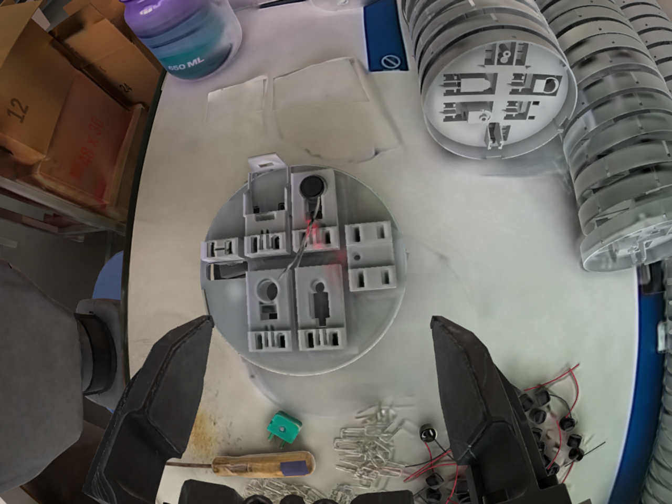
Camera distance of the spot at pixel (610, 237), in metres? 0.128
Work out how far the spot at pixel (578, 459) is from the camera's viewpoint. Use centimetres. 15.2
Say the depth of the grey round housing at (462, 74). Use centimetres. 15.8
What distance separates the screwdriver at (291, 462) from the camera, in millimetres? 178
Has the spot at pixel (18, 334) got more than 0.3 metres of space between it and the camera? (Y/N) N
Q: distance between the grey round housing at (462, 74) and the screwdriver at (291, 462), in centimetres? 27.5
